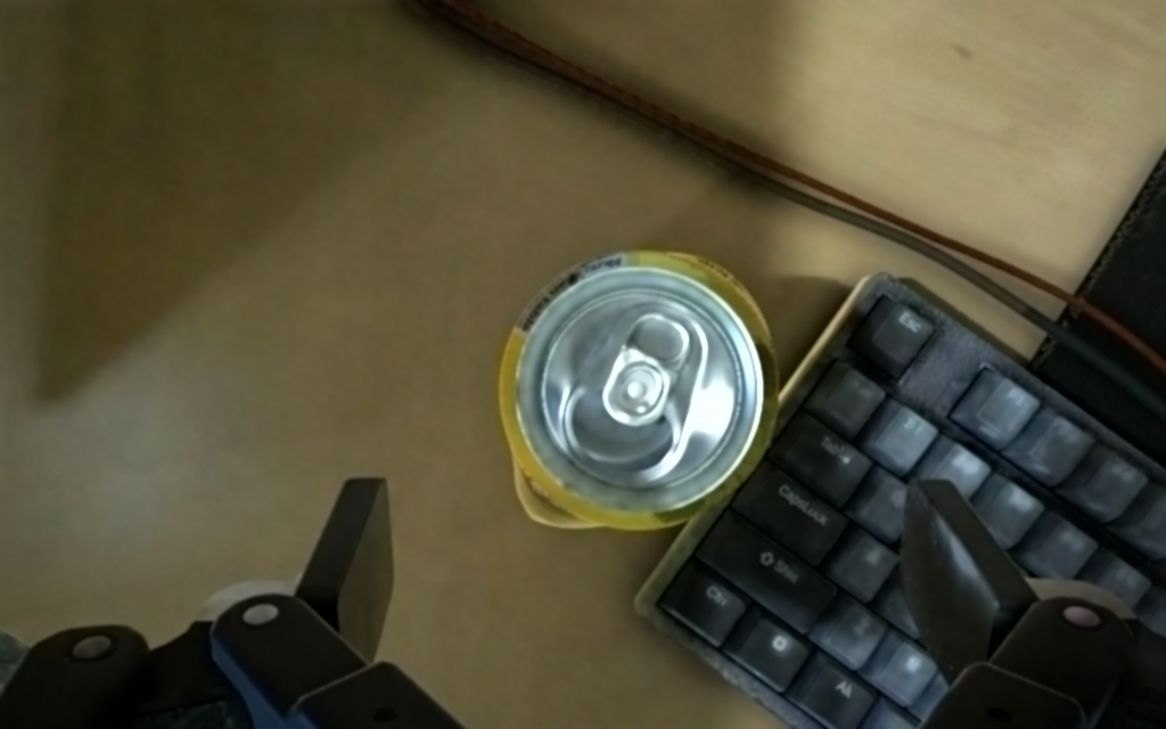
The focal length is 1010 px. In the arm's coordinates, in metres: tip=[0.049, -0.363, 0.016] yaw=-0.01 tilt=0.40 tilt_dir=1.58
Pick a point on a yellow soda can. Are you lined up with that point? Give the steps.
Yellow soda can: pixel (664, 344)
Spot straight below the gripper: (632, 477)
Gap right in the picture ≈ 0.007 m
Gap up in the picture ≈ 0.029 m
Picture right, in the arm's axes = (cos(yaw), sin(yaw)) = (cos(-0.01), sin(-0.01)) = (1.000, -0.010)
Picture up, in the arm's axes = (-sin(yaw), cos(yaw)) = (0.010, 1.000)
Move = gap right * picture right + gap up * picture up = 0.007 * (1.000, -0.010) + 0.029 * (0.010, 1.000) = (0.007, 0.029) m
Goal = tip + move = (0.049, -0.363) + (0.007, 0.029) = (0.056, -0.334) m
Length of the move = sqrt(0.007^2 + 0.029^2) = 0.030 m
Lined up (within 0.02 m)? 0.030 >= 0.02, so no
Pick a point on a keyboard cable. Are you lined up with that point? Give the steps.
Keyboard cable: pixel (1094, 355)
Spot straight below the gripper: (632, 477)
Gap right in the picture ≈ 0.156 m
Gap up in the picture ≈ 0.033 m
Picture right, in the arm's axes = (cos(yaw), sin(yaw)) = (cos(-0.01), sin(-0.01)) = (1.000, -0.010)
Picture up, in the arm's axes = (-sin(yaw), cos(yaw)) = (0.010, 1.000)
Move = gap right * picture right + gap up * picture up = 0.156 * (1.000, -0.010) + 0.033 * (0.010, 1.000) = (0.156, 0.031) m
Goal = tip + move = (0.049, -0.363) + (0.156, 0.031) = (0.205, -0.332) m
Length of the move = sqrt(0.156^2 + 0.031^2) = 0.159 m
Lined up (within 0.02 m)? 0.159 >= 0.02, so no
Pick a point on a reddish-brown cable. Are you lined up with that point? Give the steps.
Reddish-brown cable: pixel (499, 27)
Spot straight below the gripper: (632, 477)
Gap right in the picture ≈ -0.040 m
Gap up in the picture ≈ 0.141 m
Picture right, in the arm's axes = (cos(yaw), sin(yaw)) = (cos(-0.01), sin(-0.01)) = (1.000, -0.010)
Picture up, in the arm's axes = (-sin(yaw), cos(yaw)) = (0.010, 1.000)
Move = gap right * picture right + gap up * picture up = -0.040 * (1.000, -0.010) + 0.141 * (0.010, 1.000) = (-0.039, 0.141) m
Goal = tip + move = (0.049, -0.363) + (-0.039, 0.141) = (0.010, -0.222) m
Length of the move = sqrt((-0.039)^2 + 0.141^2) = 0.146 m
Lined up (within 0.02 m)? 0.146 >= 0.02, so no
